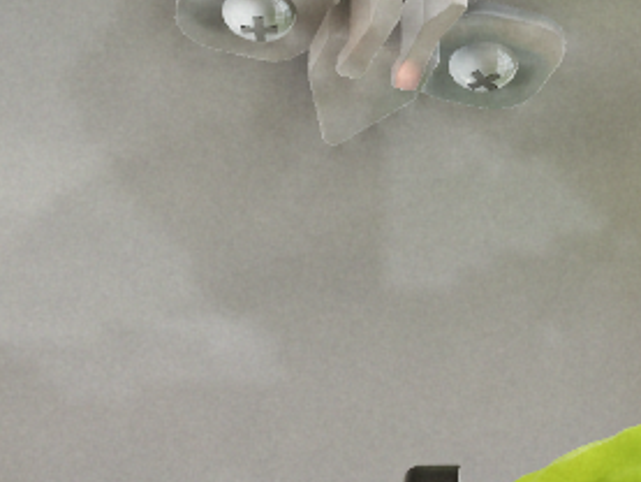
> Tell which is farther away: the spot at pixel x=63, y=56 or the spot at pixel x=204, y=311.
The spot at pixel x=204, y=311
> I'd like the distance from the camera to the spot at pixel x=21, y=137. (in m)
0.170 metres
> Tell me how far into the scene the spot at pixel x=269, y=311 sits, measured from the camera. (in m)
0.207 metres
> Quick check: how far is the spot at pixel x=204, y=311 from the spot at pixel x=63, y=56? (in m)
0.061 metres
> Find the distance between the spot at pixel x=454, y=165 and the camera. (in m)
0.172 metres
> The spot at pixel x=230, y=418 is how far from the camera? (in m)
0.243 metres
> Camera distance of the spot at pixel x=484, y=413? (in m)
0.240 metres
